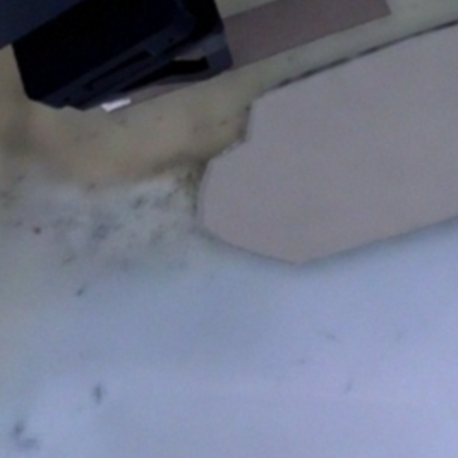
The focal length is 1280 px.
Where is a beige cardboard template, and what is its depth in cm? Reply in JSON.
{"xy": [409, 114], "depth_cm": 52.9}
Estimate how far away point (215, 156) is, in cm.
54.2
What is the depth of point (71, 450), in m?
0.51
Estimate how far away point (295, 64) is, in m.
0.55
